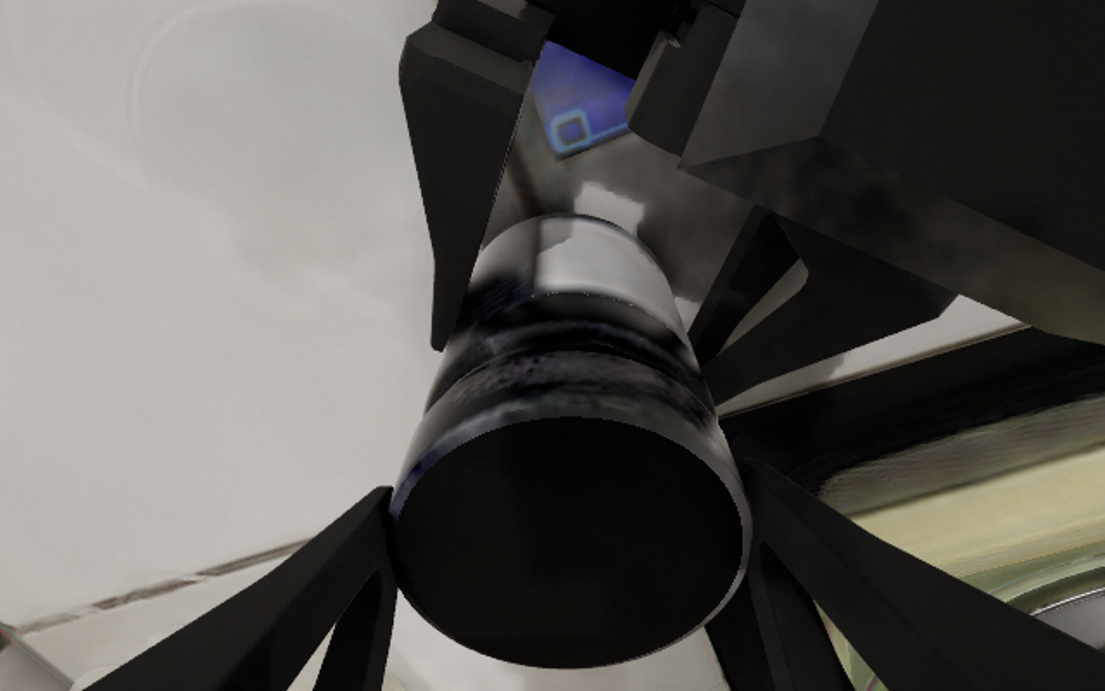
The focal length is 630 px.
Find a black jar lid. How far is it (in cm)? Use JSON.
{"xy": [627, 479], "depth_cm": 10.2}
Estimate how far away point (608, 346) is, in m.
0.115
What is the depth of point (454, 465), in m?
0.100
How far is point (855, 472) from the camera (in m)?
0.197
